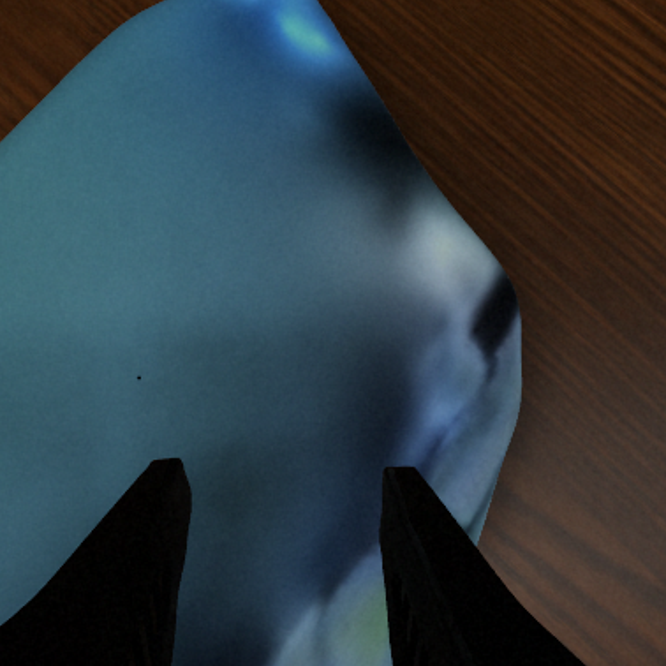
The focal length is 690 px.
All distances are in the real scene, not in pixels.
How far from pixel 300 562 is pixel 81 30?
7.50 inches

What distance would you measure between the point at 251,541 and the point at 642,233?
0.156 metres

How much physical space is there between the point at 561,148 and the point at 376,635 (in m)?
0.160

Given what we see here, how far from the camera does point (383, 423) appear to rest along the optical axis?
185 millimetres

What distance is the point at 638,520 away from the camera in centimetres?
21.3

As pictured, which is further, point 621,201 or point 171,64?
point 621,201

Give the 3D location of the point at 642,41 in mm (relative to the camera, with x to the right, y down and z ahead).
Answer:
(108, -103, 241)

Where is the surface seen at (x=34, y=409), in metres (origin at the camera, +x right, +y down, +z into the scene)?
(-0.076, 0.019, 0.173)

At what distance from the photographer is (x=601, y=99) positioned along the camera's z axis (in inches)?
9.30

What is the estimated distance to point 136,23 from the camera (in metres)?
0.189

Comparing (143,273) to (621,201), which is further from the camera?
(621,201)

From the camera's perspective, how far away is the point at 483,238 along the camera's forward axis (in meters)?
0.226

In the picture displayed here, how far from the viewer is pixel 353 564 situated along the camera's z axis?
0.181 m

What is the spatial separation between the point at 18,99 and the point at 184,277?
0.107 meters

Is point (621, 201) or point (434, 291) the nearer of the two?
point (434, 291)

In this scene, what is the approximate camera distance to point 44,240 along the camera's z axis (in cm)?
18.5

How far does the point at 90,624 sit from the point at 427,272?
139 mm

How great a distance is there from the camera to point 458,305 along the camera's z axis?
0.195m

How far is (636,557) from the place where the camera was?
0.211 meters

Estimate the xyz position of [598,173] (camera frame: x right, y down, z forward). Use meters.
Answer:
(0.088, -0.053, 0.231)

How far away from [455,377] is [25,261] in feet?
0.405
